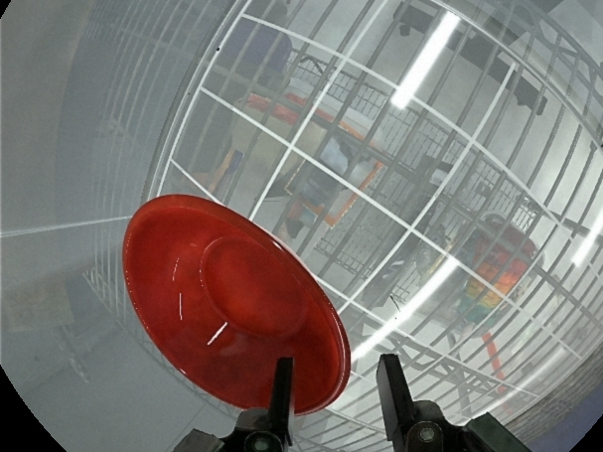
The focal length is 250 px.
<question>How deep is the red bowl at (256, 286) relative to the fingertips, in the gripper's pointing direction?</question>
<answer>Close to 6.7 centimeters.</answer>
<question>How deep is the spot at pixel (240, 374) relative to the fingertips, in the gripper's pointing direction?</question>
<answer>Close to 3.9 centimeters.</answer>
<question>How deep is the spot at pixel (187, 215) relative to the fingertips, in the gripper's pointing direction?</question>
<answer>Close to 5.2 centimeters.</answer>
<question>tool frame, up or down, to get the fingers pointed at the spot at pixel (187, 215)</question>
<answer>Shift up.</answer>
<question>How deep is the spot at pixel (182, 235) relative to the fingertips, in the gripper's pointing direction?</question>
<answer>Close to 6.6 centimeters.</answer>
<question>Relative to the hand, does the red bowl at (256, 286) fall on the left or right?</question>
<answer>Left for the red bowl at (256, 286).</answer>
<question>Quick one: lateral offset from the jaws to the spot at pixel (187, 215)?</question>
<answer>From here, 8.5 centimeters to the left.</answer>
